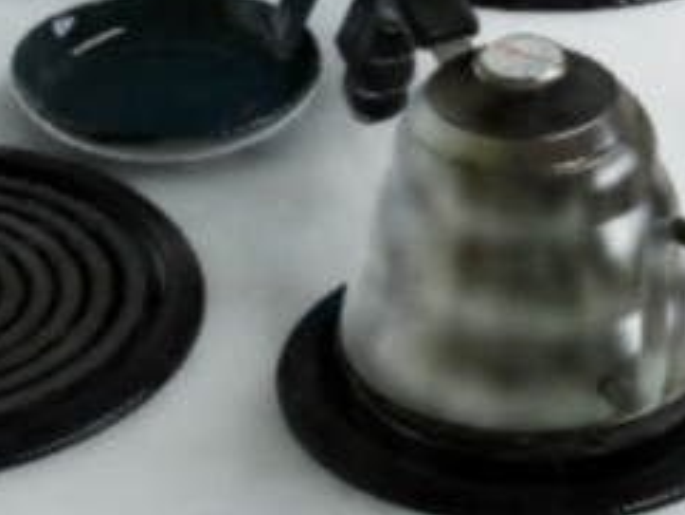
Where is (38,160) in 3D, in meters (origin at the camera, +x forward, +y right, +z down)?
(1.685, -0.125, -0.040)

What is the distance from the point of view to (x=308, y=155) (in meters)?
1.70

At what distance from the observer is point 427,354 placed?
1497mm

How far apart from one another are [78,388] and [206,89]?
7.50 inches

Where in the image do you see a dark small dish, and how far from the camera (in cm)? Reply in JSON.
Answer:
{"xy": [120, 78], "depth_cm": 174.7}

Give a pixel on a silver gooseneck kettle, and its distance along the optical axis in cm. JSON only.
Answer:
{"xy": [595, 268], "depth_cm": 148.0}

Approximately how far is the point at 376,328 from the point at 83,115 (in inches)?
10.00

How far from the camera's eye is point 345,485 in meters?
1.50

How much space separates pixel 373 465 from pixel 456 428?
33 millimetres

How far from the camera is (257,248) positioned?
5.377ft

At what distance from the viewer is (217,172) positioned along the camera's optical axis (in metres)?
1.69

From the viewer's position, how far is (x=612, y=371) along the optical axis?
4.893ft

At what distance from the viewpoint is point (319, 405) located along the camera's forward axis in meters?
1.53

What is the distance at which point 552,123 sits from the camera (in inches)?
58.18

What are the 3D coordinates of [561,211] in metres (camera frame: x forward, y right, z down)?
(1.471, 0.079, -0.016)

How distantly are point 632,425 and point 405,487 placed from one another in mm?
88
